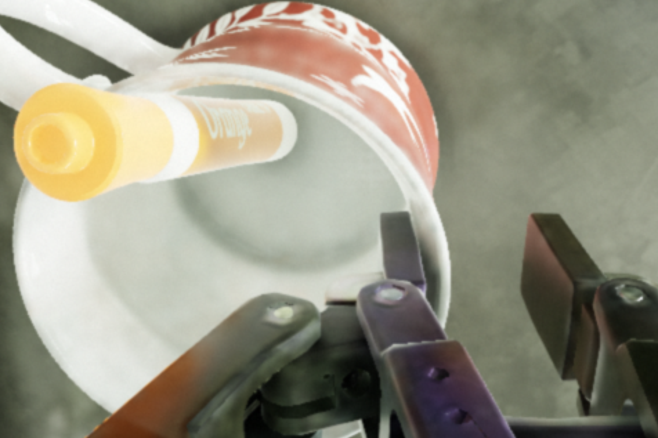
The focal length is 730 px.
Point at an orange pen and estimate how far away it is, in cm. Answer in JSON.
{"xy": [268, 127], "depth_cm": 19.4}
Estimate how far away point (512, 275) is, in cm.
25.0
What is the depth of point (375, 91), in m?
0.17
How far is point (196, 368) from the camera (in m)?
0.11
